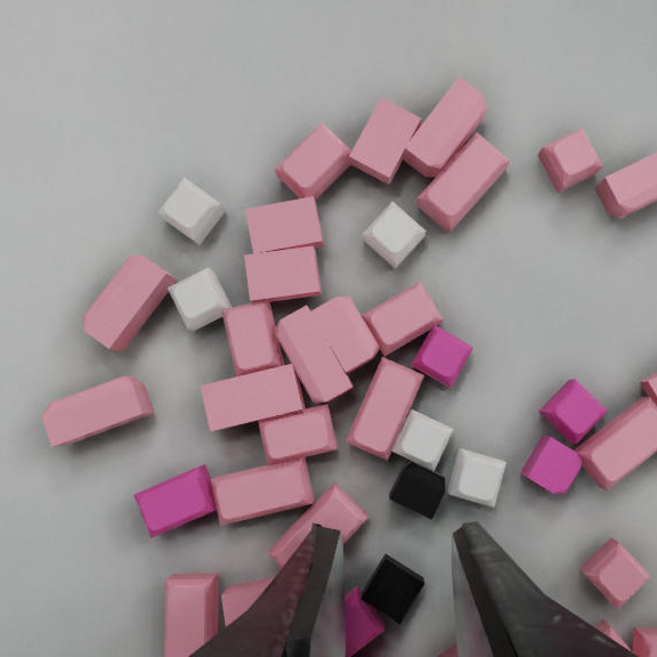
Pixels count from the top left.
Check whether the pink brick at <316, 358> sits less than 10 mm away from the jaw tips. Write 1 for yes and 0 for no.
0
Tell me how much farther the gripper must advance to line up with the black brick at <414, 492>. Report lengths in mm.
About 8 mm, forward only.
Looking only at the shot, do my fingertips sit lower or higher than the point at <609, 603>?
In the shot, the fingertips appear higher than the point at <609, 603>.
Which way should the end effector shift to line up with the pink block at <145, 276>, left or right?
Left for the pink block at <145, 276>.
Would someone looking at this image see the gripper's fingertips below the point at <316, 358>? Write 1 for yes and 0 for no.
1.
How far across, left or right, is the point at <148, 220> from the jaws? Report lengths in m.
About 0.043 m left, I think.
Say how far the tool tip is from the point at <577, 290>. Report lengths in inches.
The gap is 2.2 in.
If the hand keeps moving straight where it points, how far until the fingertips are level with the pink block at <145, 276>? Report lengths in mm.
About 37 mm.
